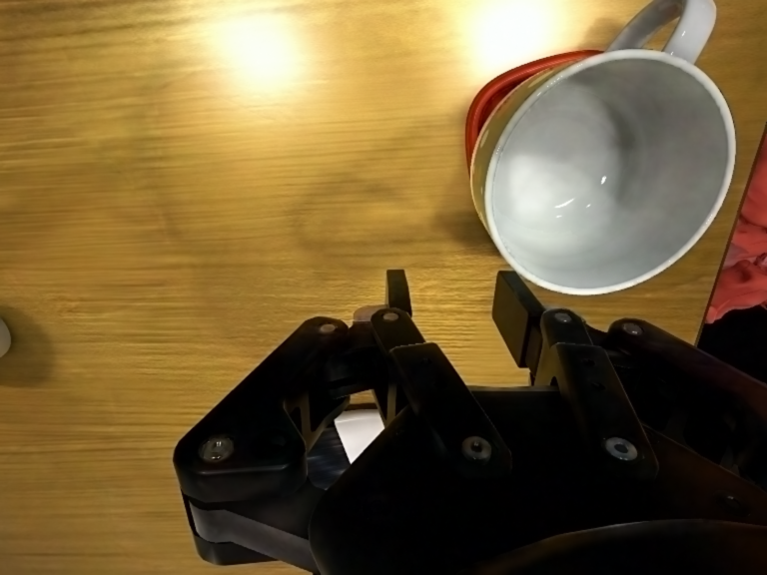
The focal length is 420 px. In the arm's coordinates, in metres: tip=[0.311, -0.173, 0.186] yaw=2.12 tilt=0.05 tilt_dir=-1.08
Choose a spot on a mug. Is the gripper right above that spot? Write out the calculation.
Mug: at (609, 189)
Spot straight below the gripper: (425, 199)
Error right in the picture ≈ 0.121 m
Error up in the picture ≈ 0.015 m
Picture right, in the arm's axes = (cos(yaw), sin(yaw)) = (cos(2.12), sin(2.12)) = (-0.522, 0.853)
Picture up, in the arm's axes = (-sin(yaw), cos(yaw)) = (-0.853, -0.522)
Move = error right · picture right + error up · picture up = 0.121 · (-0.522, 0.853) + 0.015 · (-0.853, -0.522) = (-0.076, 0.095) m
Target = tip + move = (0.311, -0.173) + (-0.076, 0.095) = (0.235, -0.078) m
Distance to move = √((-0.076)² + 0.095²) = 0.122 m
Lined up (within 0.02 m)? 0.122 ≥ 0.02, so no
